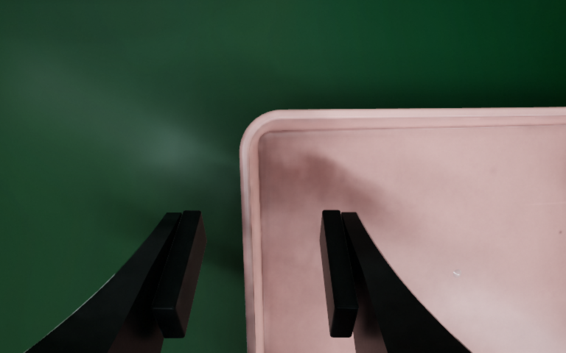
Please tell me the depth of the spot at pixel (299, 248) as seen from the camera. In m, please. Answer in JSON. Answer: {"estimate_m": 0.228}
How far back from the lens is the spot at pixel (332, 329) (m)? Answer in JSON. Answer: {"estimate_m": 0.112}
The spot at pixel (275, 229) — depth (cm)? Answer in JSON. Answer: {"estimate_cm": 22.4}
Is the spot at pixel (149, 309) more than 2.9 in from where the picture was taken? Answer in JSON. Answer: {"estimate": true}
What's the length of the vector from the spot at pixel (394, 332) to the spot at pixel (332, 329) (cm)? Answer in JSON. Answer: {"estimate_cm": 2.9}
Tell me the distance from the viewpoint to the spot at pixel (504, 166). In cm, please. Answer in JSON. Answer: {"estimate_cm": 23.6}
